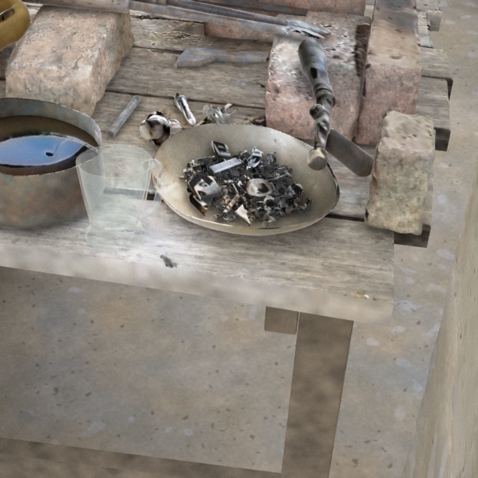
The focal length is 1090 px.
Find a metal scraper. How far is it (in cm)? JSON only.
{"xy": [205, 55], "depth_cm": 138.6}
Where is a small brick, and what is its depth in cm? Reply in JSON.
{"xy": [399, 167], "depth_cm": 108.3}
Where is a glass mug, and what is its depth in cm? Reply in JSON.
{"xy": [112, 175], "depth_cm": 108.9}
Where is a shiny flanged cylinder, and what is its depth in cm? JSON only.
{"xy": [157, 128], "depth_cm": 121.6}
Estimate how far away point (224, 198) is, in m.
1.154
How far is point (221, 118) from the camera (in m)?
1.230
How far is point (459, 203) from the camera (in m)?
2.466
